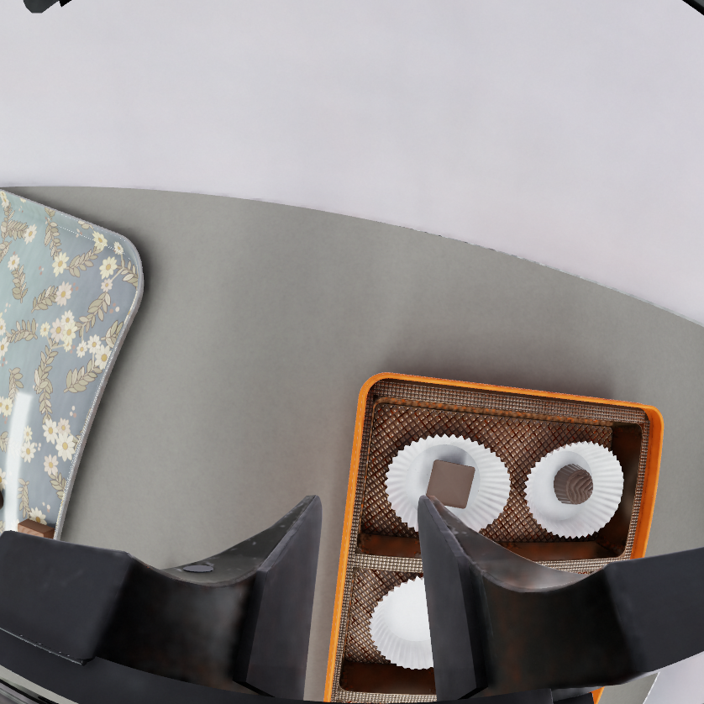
[request] How much is the distance from the dark square chocolate located at (x=455, y=477) to the white paper cup located at (x=601, y=496)?
[reply] Approx. 11.8 cm
[request] how far away is the dark brown round chocolate located at (x=569, y=480) from the orange box located at (x=652, y=473)
[reply] Approx. 6.0 cm
[request] Could you estimate how far the orange box located at (x=652, y=473) is from the camera?
[reply] Approx. 21.2 cm
[request] Is the white paper cup located at (x=601, y=496) further back in the scene than the blue floral tray located at (x=20, y=309)?
[reply] No
[request] Quick check: how far is the spot at pixel (x=612, y=102) from the blue floral tray located at (x=20, y=309)?
[reply] Approx. 43.7 cm
